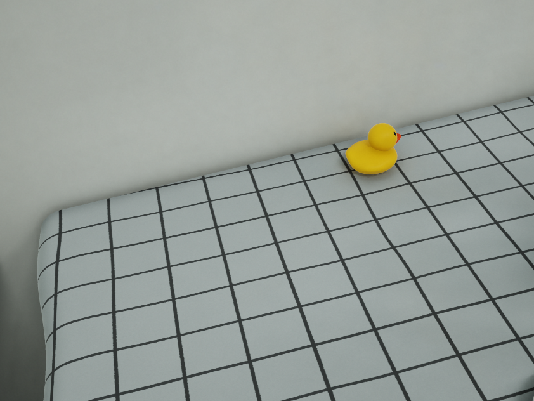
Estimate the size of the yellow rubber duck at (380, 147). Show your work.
Actual size: about 5.4 cm
Endpoints: (355, 170), (397, 133)
Size in the image = sqrt((397 - 355)^2 + (170 - 133)^2) = 56 px
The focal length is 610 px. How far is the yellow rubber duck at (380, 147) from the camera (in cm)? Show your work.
Depth = focal length * actual size / size in the image = 610 * 5.4 / 56 = 58.8 cm
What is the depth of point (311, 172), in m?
0.608
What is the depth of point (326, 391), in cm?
41.4
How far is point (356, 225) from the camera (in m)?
0.541
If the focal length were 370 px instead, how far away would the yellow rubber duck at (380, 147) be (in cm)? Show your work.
Depth = focal length * actual size / size in the image = 370 * 5.4 / 56 = 35.7 cm
